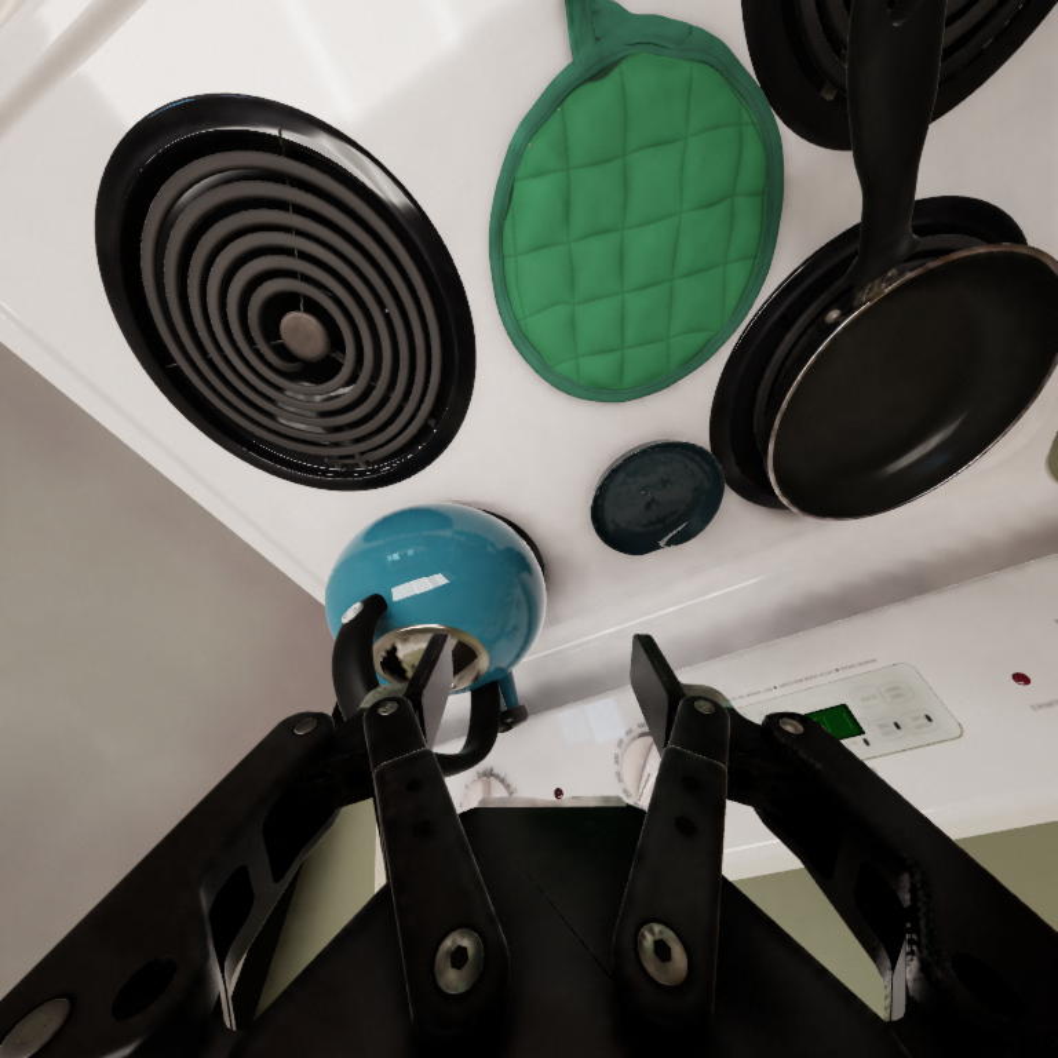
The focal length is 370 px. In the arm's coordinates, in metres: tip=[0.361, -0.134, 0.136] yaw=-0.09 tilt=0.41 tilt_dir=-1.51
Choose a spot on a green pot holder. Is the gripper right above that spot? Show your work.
Green pot holder: at (675, 219)
Going straight down, the gripper lands at: (518, 438)
Offset right in the picture: about 0.103 m
Offset up in the picture: about 0.149 m
Picture right, in the arm's axes = (cos(yaw), sin(yaw)) = (cos(-0.09), sin(-0.09)) = (0.996, -0.090)
Picture up, in the arm's axes = (-sin(yaw), cos(yaw)) = (0.090, 0.996)
Move = offset right * picture right + offset up * picture up = 0.103 * (0.996, -0.090) + 0.149 * (0.090, 0.996) = (0.116, 0.139) m
Goal = tip + move = (0.361, -0.134) + (0.116, 0.139) = (0.477, 0.005) m
Length of the move = sqrt(0.116^2 + 0.139^2) = 0.181 m
Lined up (within 0.02 m)? 0.181 >= 0.02, so no
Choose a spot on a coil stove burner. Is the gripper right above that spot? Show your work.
Coil stove burner: at (305, 174)
Going straight down, the gripper lands at: (518, 438)
Offset right in the picture: about -0.121 m
Offset up in the picture: about 0.167 m
Picture right, in the arm's axes = (cos(yaw), sin(yaw)) = (cos(-0.09), sin(-0.09)) = (0.996, -0.090)
Picture up, in the arm's axes = (-sin(yaw), cos(yaw)) = (0.090, 0.996)
Move = offset right * picture right + offset up * picture up = -0.121 * (0.996, -0.090) + 0.167 * (0.090, 0.996) = (-0.105, 0.177) m
Goal = tip + move = (0.361, -0.134) + (-0.105, 0.177) = (0.256, 0.043) m
Length of the move = sqrt((-0.105)^2 + 0.177^2) = 0.206 m
Lined up (within 0.02 m)? 0.206 >= 0.02, so no
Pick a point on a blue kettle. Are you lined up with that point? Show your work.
Blue kettle: at (438, 555)
Going straight down, the gripper lands at: (518, 438)
Offset right in the picture: about -0.064 m
Offset up in the picture: about -0.053 m
Picture right, in the arm's axes = (cos(yaw), sin(yaw)) = (cos(-0.09), sin(-0.09)) = (0.996, -0.090)
Picture up, in the arm's axes = (-sin(yaw), cos(yaw)) = (0.090, 0.996)
Move = offset right * picture right + offset up * picture up = -0.064 * (0.996, -0.090) + (-0.053) * (0.090, 0.996) = (-0.069, -0.047) m
Goal = tip + move = (0.361, -0.134) + (-0.069, -0.047) = (0.292, -0.181) m
Length of the move = sqrt((-0.069)^2 + (-0.047)^2) = 0.083 m
Lined up (within 0.02 m)? 0.083 >= 0.02, so no
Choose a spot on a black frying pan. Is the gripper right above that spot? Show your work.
Black frying pan: at (886, 356)
Going straight down, the gripper lands at: (518, 438)
Offset right in the picture: about 0.290 m
Offset up in the picture: about 0.067 m
Picture right, in the arm's axes = (cos(yaw), sin(yaw)) = (cos(-0.09), sin(-0.09)) = (0.996, -0.090)
Picture up, in the arm's axes = (-sin(yaw), cos(yaw)) = (0.090, 0.996)
Move = offset right * picture right + offset up * picture up = 0.290 * (0.996, -0.090) + 0.067 * (0.090, 0.996) = (0.295, 0.041) m
Goal = tip + move = (0.361, -0.134) + (0.295, 0.041) = (0.656, -0.093) m
Length of the move = sqrt(0.295^2 + 0.041^2) = 0.298 m
Lined up (within 0.02 m)? 0.298 >= 0.02, so no
